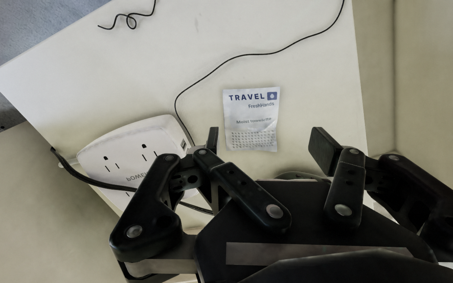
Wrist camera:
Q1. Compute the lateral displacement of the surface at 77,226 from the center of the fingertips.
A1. It's 24.4 centimeters left.

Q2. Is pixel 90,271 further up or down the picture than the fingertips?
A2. Pixel 90,271 is further down in the picture.

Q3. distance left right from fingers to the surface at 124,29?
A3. It comes to 12.7 centimeters left.

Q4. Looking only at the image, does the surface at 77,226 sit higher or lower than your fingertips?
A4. In the image, the surface at 77,226 appears lower than the fingertips.

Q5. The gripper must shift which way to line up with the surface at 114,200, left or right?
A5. From what I can see, left.

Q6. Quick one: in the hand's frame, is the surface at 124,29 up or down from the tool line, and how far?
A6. Move the gripper 7.8 centimeters up.

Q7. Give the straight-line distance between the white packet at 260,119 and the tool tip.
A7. Roughly 5.4 centimeters.

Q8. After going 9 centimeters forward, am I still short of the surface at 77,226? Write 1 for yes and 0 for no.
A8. 0

